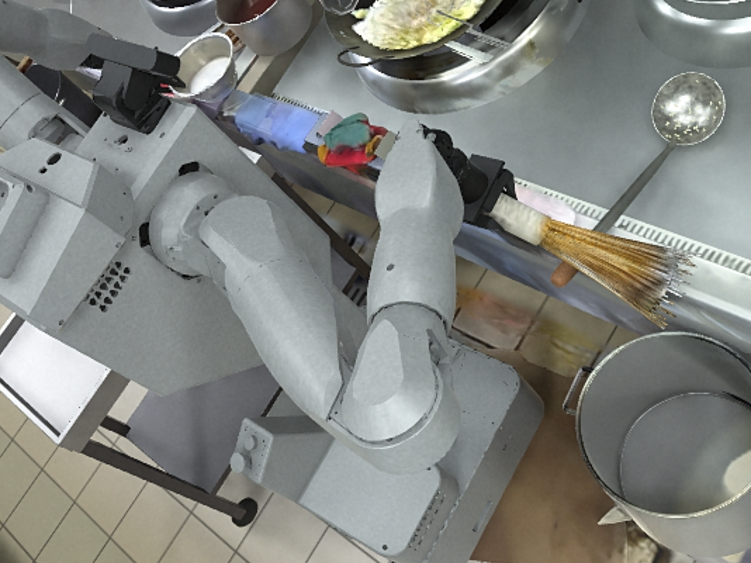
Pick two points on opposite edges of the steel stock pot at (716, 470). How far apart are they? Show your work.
Actual size ≈ 39.5 cm
Edge pixels: (625, 343), (749, 547)
Size in pixels = √((749 - 625)² + (547 - 343)²) = 239 px
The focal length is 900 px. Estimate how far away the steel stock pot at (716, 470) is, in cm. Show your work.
Depth = focal length · actual size / size in pixels = 900 · 39.5 / 239 = 148.7 cm
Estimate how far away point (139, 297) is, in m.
1.332
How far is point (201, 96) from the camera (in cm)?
201.0
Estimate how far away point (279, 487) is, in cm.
178.9
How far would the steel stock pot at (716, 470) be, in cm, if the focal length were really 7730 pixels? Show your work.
Depth = focal length · actual size / size in pixels = 7730 · 39.5 / 239 = 1277.6 cm
